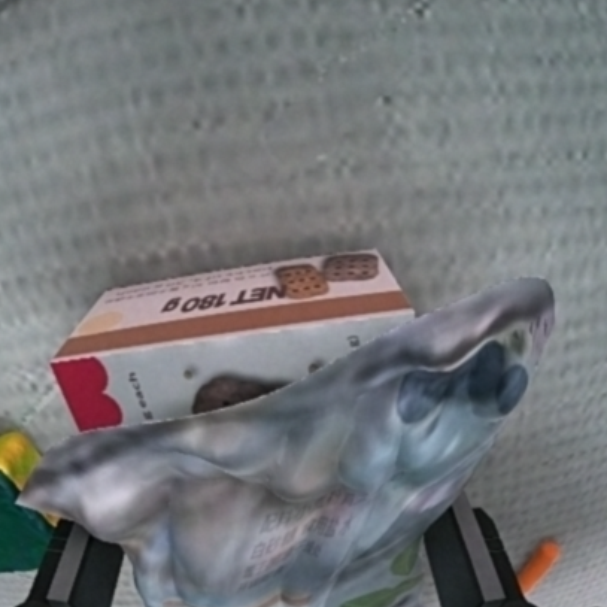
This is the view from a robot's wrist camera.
From the camera, how far is the spot at pixel (263, 275)? Answer: Around 14.7 cm.
Give me the direct distance from the spot at pixel (263, 275) to the spot at pixel (424, 9). Answer: Around 10.0 cm.
Work out how far the spot at pixel (137, 149) is from the camera's viewpoint. Answer: Around 14.2 cm.
Looking at this photo, what's the depth of the spot at pixel (495, 279)? Answer: Around 16.6 cm.
Could you work out the distance between the spot at pixel (495, 279) and the spot at pixel (525, 14)? Answer: Around 9.6 cm.
